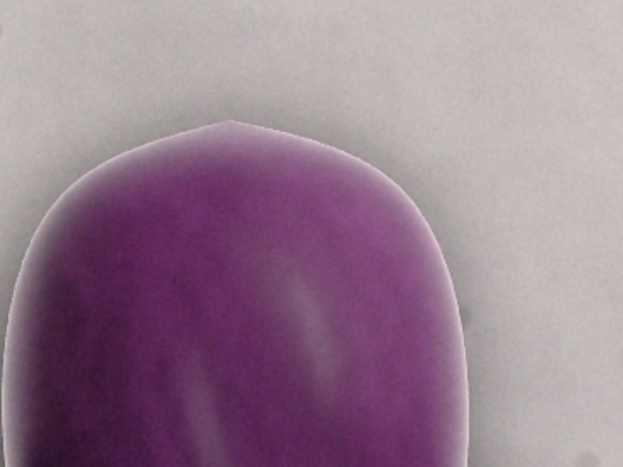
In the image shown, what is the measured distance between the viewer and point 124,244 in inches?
4.05

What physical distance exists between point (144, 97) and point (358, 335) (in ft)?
0.156

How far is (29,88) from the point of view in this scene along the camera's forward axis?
0.459 feet

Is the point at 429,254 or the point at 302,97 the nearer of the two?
the point at 429,254

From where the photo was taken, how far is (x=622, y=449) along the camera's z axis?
139mm

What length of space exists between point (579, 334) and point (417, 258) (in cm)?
3.7

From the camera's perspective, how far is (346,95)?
0.463ft

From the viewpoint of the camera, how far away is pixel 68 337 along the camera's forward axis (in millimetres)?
103

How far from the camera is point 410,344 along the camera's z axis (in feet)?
0.346

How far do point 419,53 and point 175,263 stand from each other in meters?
0.050

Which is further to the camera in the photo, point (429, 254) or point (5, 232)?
point (5, 232)

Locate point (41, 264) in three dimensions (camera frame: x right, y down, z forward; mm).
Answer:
(-21, 2, 108)

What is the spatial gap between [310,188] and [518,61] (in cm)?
4.4

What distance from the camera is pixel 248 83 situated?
14.1 centimetres

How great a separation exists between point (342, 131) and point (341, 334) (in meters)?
0.043

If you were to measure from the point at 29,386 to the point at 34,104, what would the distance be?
42 millimetres

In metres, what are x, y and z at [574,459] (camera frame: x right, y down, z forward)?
(0.025, 0.022, 0.139)

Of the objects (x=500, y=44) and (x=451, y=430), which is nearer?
(x=451, y=430)

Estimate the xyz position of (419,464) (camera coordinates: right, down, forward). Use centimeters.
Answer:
(0.8, 1.7, 10.6)

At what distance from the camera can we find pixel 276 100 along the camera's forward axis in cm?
14.1

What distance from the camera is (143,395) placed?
0.100m
